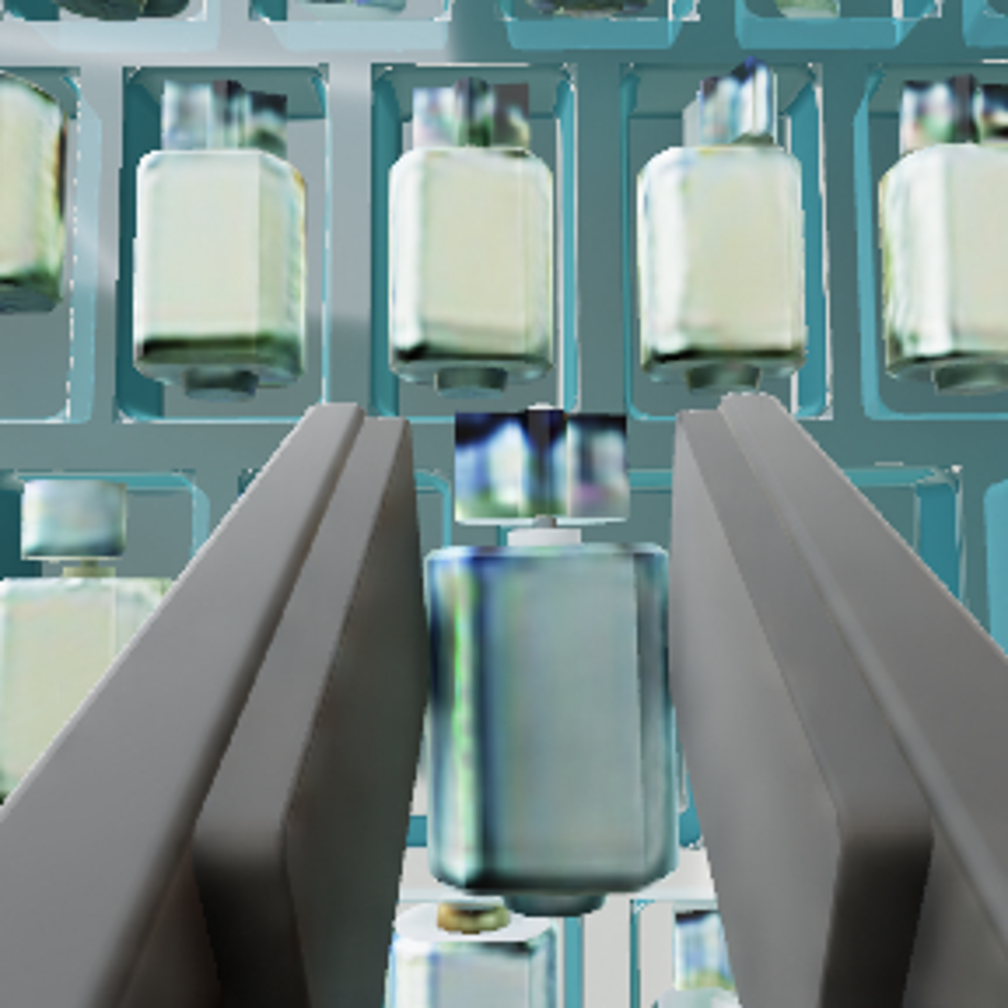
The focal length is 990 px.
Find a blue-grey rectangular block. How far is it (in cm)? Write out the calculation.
Position in the image: (533, 628)
Opposite edges: (547, 406), (554, 916)
Apparent size = √((554 − 547)² + (916 − 406)²) = 510 px
Actual size ≈ 3.9 cm
Distance from the camera = focal length × actual size / apparent size = 990 × 3.9 / 510 = 7.6 cm
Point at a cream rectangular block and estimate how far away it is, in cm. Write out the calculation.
Position in the image: (477, 327)
Opposite edges: (470, 77), (470, 398)
Apparent size = 398 − 77 = 321 px
Actual size ≈ 4.0 cm
Distance from the camera = focal length × actual size / apparent size = 990 × 4.0 / 321 = 12.3 cm
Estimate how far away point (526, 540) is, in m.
0.078
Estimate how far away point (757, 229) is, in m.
0.115
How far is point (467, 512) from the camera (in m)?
0.080
